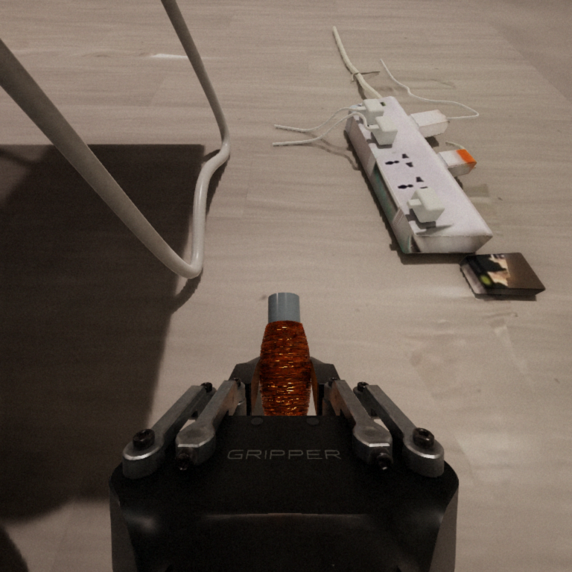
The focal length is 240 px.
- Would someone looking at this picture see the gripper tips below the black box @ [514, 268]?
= yes
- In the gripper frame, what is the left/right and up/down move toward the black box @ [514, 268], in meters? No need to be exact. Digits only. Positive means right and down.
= 0.28, -0.07
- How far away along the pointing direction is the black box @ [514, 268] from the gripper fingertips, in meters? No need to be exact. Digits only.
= 0.12
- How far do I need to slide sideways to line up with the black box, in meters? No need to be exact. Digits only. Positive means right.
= 0.28
